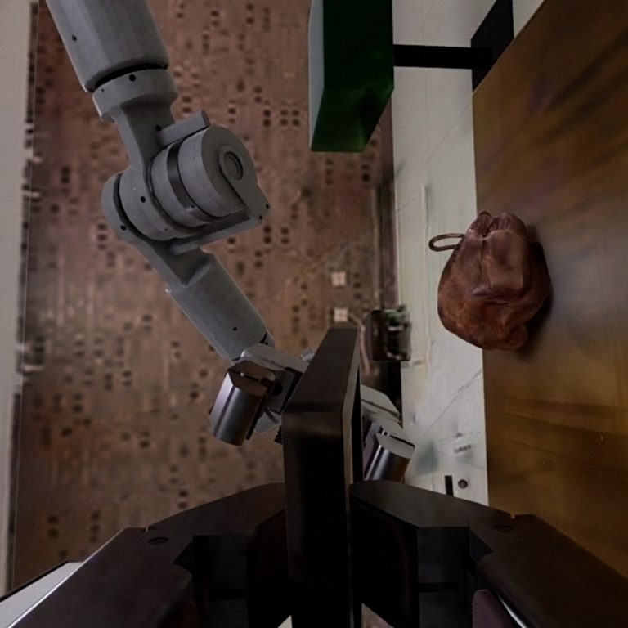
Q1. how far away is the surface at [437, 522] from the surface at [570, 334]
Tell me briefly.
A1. My estimate is 24.8 cm.

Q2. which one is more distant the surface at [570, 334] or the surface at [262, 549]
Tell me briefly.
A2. I think the surface at [570, 334].

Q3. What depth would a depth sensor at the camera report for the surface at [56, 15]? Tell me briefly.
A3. Estimated at 54.3 cm.

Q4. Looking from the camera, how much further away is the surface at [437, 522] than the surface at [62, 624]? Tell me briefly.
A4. Approximately 5.0 cm.

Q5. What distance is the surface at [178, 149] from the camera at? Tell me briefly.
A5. Estimated at 54.8 cm.

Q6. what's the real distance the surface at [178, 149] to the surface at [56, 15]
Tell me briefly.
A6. Straight line: 17.2 cm.

